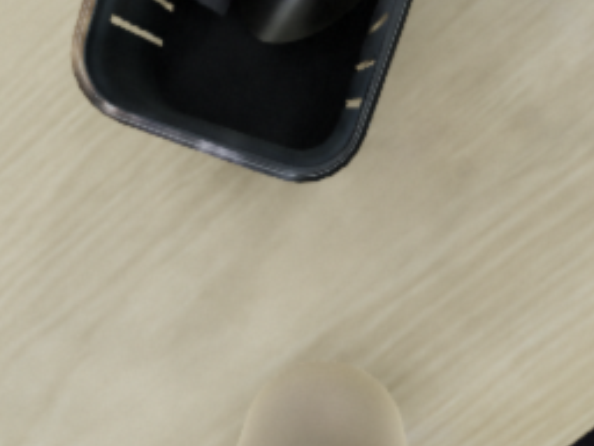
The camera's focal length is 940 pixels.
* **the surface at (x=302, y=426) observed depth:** 0.22 metres
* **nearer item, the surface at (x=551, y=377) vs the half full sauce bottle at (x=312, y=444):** The half full sauce bottle at (x=312, y=444)
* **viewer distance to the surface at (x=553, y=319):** 0.31 metres
